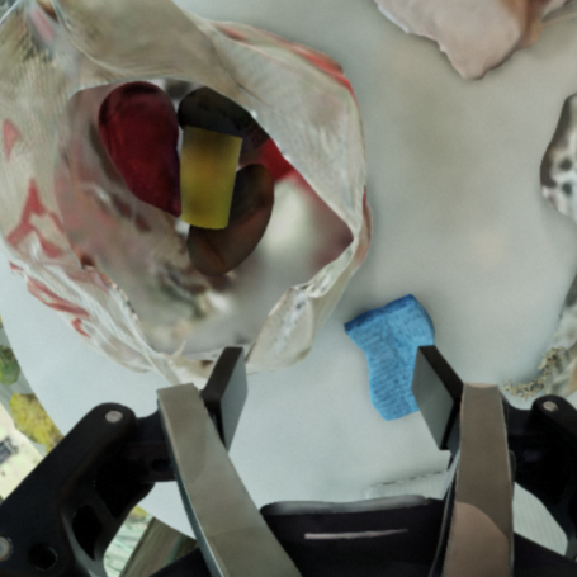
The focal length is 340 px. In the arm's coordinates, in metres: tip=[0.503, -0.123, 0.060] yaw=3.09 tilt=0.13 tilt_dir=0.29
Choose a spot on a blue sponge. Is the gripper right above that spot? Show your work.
Blue sponge: at (392, 395)
Where the gripper would land: (340, 281)
Error right in the picture ≈ 0.048 m
Error up in the picture ≈ -0.116 m
Picture right, in the arm's axes = (cos(yaw), sin(yaw)) = (cos(3.09), sin(3.09)) = (-0.999, 0.052)
Picture up, in the arm's axes = (-sin(yaw), cos(yaw)) = (-0.052, -0.999)
Move = error right · picture right + error up · picture up = 0.048 · (-0.999, 0.052) + (-0.116) · (-0.052, -0.999) = (-0.042, 0.118) m
New position = tip + move = (0.503, -0.123) + (-0.042, 0.118) = (0.461, -0.005) m
Length of the move = √((-0.042)² + 0.118²) = 0.125 m
Lined up (within 0.02 m)? 0.125 ≥ 0.02, so no
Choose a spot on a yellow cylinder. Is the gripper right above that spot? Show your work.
Yellow cylinder: at (213, 165)
Where the gripper would land: (340, 281)
Error right in the picture ≈ -0.087 m
Error up in the picture ≈ 0.075 m
Picture right, in the arm's axes = (cos(yaw), sin(yaw)) = (cos(3.09), sin(3.09)) = (-0.999, 0.052)
Picture up, in the arm's axes = (-sin(yaw), cos(yaw)) = (-0.052, -0.999)
Move = error right · picture right + error up · picture up = -0.087 · (-0.999, 0.052) + 0.075 · (-0.052, -0.999) = (0.083, -0.079) m
New position = tip + move = (0.503, -0.123) + (0.083, -0.079) = (0.586, -0.202) m
Length of the move = √(0.083² + (-0.079)²) = 0.115 m
Lined up (within 0.02 m)? 0.115 ≥ 0.02, so no
